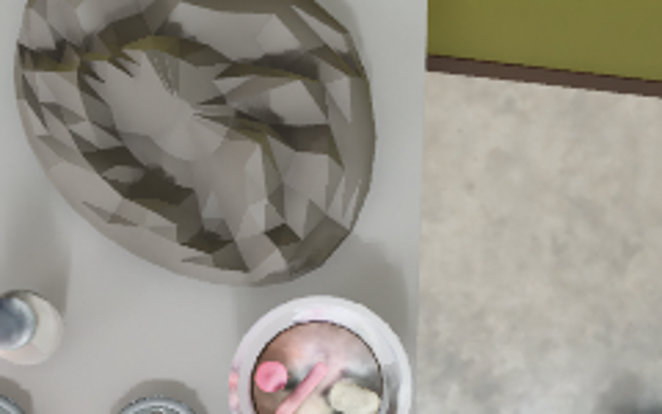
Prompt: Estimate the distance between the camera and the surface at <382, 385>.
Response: 81.0 cm

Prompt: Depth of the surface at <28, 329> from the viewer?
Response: 73.4 cm

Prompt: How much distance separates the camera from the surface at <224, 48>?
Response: 82.7 cm

